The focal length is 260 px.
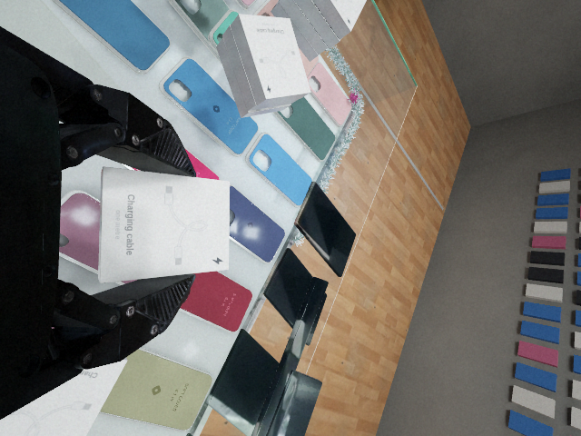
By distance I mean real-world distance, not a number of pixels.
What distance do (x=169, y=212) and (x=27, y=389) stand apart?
0.109 meters

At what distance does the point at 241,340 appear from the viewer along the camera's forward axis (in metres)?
0.281

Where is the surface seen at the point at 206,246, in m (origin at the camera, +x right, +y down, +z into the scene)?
(-0.061, 0.021, 0.189)

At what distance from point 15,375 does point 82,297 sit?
36 mm

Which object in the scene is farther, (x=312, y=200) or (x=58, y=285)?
(x=312, y=200)

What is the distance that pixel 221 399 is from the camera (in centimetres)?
26.6

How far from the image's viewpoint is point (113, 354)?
11.0 cm

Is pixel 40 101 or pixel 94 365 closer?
pixel 40 101

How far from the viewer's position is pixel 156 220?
0.170 metres

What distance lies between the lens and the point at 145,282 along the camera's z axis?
155mm

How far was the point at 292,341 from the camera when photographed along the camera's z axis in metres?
0.301

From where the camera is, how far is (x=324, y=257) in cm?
36.4

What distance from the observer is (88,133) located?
3.79 inches

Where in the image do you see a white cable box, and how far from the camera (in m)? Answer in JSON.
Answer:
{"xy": [138, 225], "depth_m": 0.163}

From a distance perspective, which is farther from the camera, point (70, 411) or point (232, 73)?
point (232, 73)

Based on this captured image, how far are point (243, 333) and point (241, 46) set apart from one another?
11.73 inches

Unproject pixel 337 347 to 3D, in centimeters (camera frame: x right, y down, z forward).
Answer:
(32.2, 89.1, 180.8)

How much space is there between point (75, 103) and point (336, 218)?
318mm
